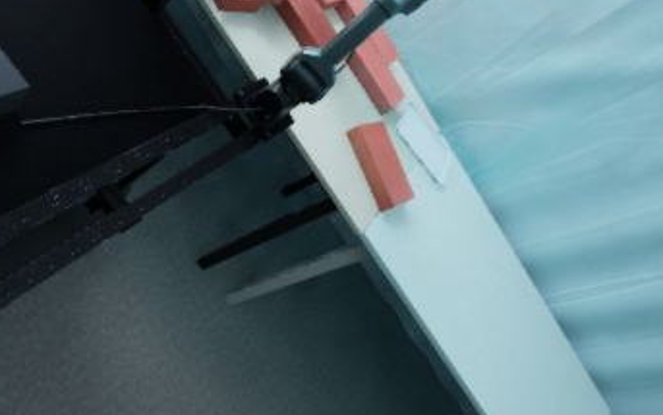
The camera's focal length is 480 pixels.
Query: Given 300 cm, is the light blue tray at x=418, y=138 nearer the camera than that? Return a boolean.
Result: true
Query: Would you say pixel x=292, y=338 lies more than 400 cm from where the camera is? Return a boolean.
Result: false
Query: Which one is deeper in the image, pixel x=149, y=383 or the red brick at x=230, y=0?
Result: pixel x=149, y=383
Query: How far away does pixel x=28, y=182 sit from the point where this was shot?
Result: about 71 cm
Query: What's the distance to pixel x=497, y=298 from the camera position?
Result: about 159 cm
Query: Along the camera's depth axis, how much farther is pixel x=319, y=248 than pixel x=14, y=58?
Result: about 141 cm
